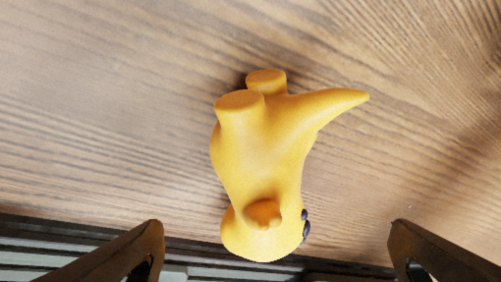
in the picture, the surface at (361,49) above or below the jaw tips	Above.
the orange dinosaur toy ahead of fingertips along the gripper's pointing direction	4 cm.
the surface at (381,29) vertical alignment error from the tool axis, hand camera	Up by 7 cm.
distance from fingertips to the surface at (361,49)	14 cm.
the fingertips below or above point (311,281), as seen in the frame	Above.
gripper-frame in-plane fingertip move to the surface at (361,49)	Right by 6 cm, up by 5 cm.
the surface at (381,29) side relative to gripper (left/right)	Right.
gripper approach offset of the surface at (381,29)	11 cm.
